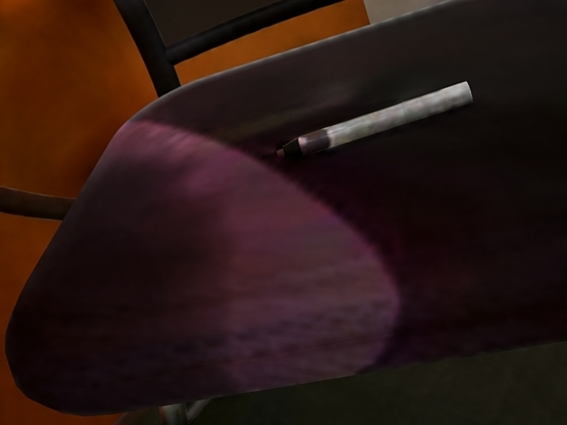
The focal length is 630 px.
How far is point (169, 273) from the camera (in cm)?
37.9
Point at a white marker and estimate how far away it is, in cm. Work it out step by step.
Location: (334, 139)
Edges: (277, 154), (470, 91)
Apparent size = sqrt((470 - 277)^2 + (154 - 91)^2) = 203 px
True size: about 13.3 cm
Distance = focal length * true size / apparent size = 630 * 13.3 / 203 = 41.3 cm
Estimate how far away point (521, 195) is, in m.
0.32
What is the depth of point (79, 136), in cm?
76.1
